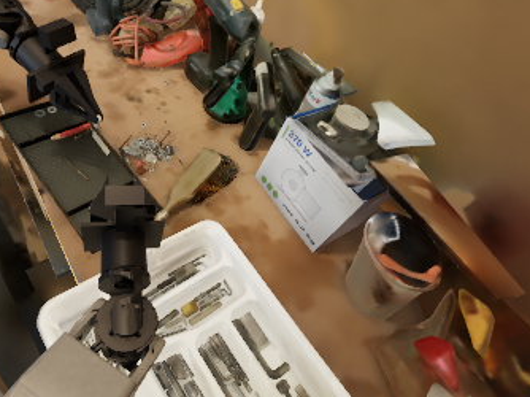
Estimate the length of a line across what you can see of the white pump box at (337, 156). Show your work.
True span ≈ 29.0 cm
Opposite edges: (280, 209), (394, 105)
Span in the image = √((394 - 280)² + (209 - 105)²) = 154 px
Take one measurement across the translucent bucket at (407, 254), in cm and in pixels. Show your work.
True span ≈ 14.1 cm
Opposite edges: (365, 227), (410, 300)
Span in the image = √((410 - 365)² + (300 - 227)²) = 86 px
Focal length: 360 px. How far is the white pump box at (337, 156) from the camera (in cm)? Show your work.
Depth = focal length · true span / span in the image = 360 · 29.0 / 154 = 67.8 cm
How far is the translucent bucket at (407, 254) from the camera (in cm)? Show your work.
Depth = focal length · true span / span in the image = 360 · 14.1 / 86 = 59.0 cm
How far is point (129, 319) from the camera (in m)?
0.375
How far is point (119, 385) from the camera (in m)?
0.338
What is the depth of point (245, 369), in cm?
55.6
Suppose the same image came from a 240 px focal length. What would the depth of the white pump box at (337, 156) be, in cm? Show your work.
Depth = focal length · true span / span in the image = 240 · 29.0 / 154 = 45.2 cm
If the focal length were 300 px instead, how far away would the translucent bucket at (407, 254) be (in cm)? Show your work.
Depth = focal length · true span / span in the image = 300 · 14.1 / 86 = 49.2 cm
